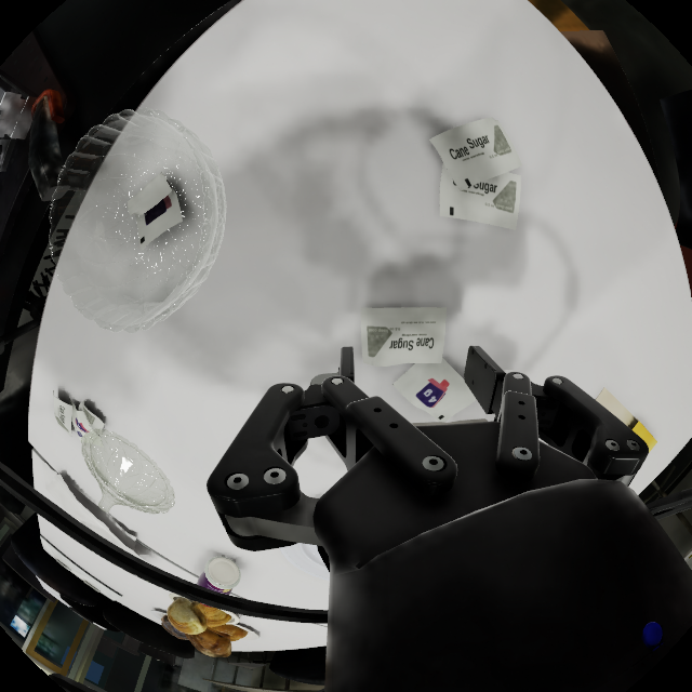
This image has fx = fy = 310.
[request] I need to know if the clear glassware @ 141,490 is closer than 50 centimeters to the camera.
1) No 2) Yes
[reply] 2) Yes
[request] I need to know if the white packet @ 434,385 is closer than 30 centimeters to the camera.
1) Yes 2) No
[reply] 1) Yes
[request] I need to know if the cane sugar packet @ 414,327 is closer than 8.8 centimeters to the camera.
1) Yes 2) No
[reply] 2) No
